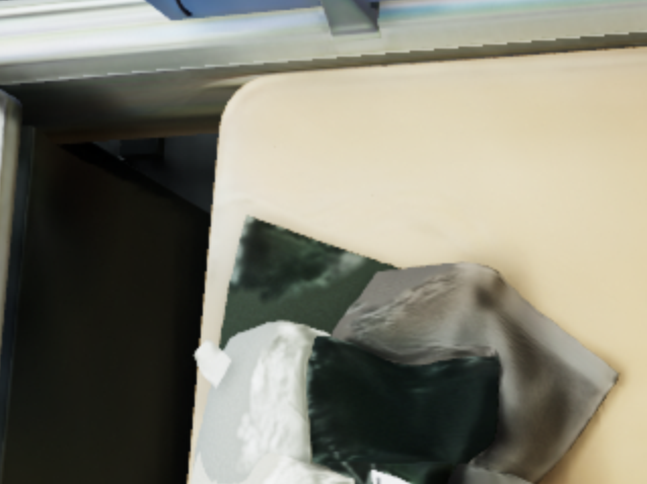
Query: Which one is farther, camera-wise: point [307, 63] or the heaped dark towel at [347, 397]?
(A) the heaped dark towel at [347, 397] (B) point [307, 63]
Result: B
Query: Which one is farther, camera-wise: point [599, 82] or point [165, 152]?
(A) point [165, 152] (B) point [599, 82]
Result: A
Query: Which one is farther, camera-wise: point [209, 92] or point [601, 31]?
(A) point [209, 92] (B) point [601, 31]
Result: A
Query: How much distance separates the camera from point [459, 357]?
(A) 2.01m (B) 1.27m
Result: B
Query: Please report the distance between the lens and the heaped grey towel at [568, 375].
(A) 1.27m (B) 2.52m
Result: A
